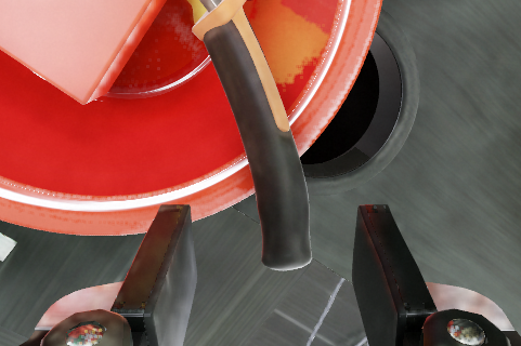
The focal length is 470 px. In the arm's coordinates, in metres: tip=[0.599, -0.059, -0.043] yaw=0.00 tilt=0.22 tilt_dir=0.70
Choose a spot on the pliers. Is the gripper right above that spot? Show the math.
Pliers: pixel (270, 161)
Spot straight below the gripper: (248, 174)
Offset right in the picture ≈ 0.005 m
Offset up in the picture ≈ 0.009 m
Picture right, in the arm's axes = (cos(yaw), sin(yaw)) = (cos(0.00), sin(0.00)) = (1.000, 0.000)
Picture up, in the arm's axes = (-sin(yaw), cos(yaw)) = (0.000, 1.000)
Move = offset right · picture right + offset up · picture up = 0.005 · (1.000, 0.000) + 0.009 · (0.000, 1.000) = (0.005, 0.009) m
Target = tip + move = (0.599, -0.059) + (0.005, 0.009) = (0.604, -0.050) m
Distance to move = √(0.005² + 0.009²) = 0.010 m
Lined up (within 0.02 m)? 0.010 < 0.02, so yes
